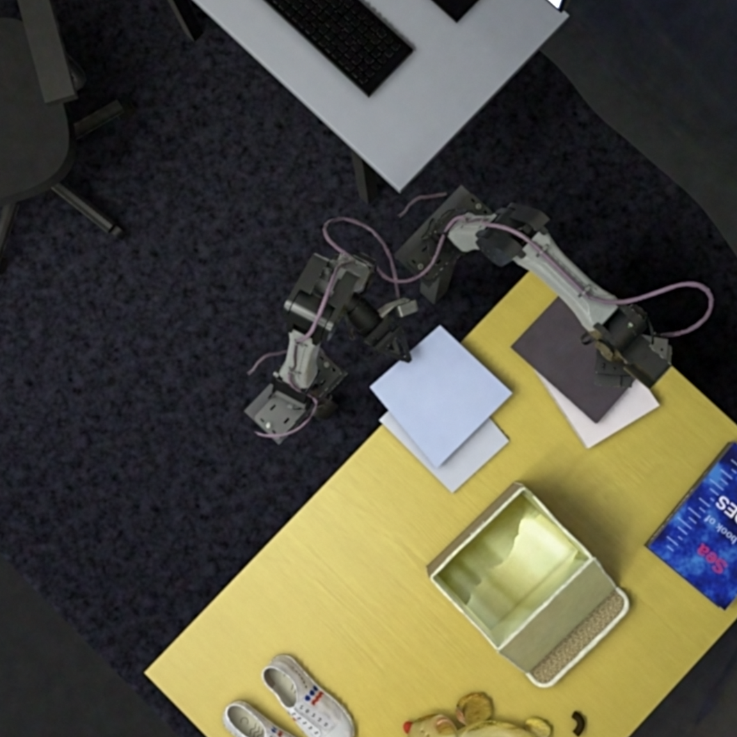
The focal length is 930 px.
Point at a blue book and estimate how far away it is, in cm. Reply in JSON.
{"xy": [731, 488], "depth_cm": 188.8}
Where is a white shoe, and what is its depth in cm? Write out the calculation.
Position in the image: (289, 680)
Opposite edges: (294, 720), (324, 689)
Apparent size = √((324 − 294)² + (720 − 689)²) = 43 px
Real size ≈ 8.9 cm
Depth = focal length × real size / apparent size = 930 × 8.9 / 43 = 192.5 cm
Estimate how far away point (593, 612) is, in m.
1.908
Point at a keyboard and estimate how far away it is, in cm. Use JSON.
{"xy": [312, 5], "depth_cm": 201.2}
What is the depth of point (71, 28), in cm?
283.1
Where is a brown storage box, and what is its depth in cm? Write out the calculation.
Position in the image: (511, 567)
Opposite edges: (469, 524), (589, 649)
Apparent size = √((589 − 469)² + (649 − 524)²) = 173 px
Real size ≈ 36.0 cm
Depth = focal length × real size / apparent size = 930 × 36.0 / 173 = 193.5 cm
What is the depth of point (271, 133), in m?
2.782
